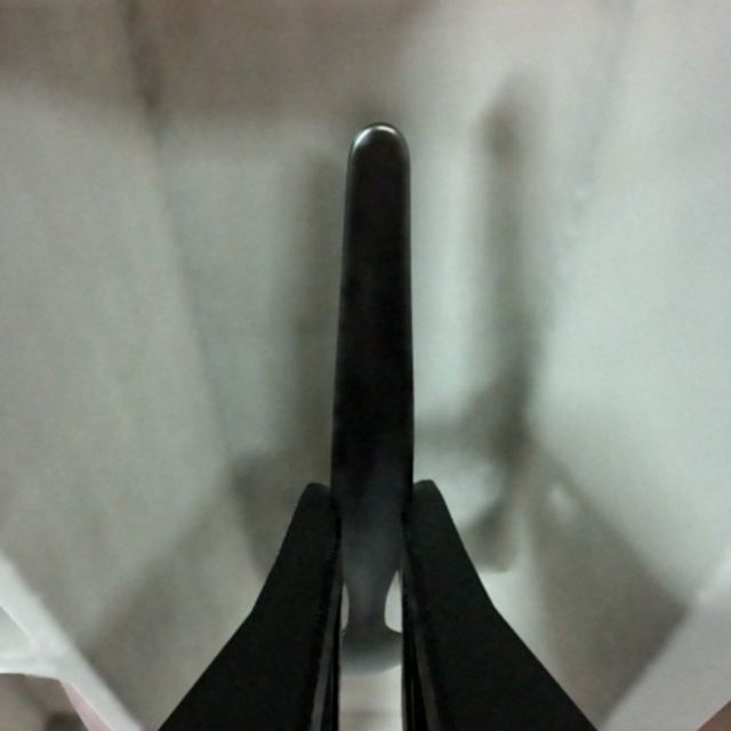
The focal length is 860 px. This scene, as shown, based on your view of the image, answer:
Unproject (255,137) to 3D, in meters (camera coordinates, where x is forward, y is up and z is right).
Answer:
(0.103, 0.027, -0.013)

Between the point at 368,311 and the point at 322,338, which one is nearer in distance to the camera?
the point at 368,311

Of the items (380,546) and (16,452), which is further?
(380,546)

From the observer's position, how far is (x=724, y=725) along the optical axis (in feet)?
1.004

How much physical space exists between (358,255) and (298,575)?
1.61 inches

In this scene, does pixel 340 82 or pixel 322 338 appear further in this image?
pixel 322 338

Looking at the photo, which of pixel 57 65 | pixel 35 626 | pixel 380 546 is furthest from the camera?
pixel 380 546

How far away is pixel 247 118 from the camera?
0.101 m

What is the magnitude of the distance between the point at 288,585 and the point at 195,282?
1.76 inches

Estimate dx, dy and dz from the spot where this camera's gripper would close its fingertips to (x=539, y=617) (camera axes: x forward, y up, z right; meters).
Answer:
(0.026, -0.026, 0.032)

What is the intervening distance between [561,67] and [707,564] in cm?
5.7

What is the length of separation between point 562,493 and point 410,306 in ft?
0.177

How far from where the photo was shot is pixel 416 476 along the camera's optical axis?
16.6cm

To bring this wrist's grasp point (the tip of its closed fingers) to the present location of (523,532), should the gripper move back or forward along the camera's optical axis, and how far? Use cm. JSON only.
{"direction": "forward", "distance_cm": 2.6}

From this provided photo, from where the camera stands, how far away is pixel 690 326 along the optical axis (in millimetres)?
88

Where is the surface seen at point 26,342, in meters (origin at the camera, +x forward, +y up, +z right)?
(0.083, 0.002, -0.033)

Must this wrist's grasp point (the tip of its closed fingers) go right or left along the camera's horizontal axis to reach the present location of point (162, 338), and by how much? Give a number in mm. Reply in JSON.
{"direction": "left", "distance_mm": 28}

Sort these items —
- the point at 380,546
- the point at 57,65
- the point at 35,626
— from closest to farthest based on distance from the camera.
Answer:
the point at 57,65
the point at 35,626
the point at 380,546

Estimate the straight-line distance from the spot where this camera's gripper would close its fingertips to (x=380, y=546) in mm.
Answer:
9

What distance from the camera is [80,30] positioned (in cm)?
8.2

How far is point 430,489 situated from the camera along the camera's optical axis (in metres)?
0.125

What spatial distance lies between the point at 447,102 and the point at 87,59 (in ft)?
0.130

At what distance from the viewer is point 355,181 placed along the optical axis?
0.281 ft

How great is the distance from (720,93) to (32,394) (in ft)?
0.231

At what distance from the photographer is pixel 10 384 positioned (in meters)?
0.081

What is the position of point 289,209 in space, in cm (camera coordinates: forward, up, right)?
(11.2, 2.0, -1.0)

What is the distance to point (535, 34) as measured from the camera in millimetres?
92
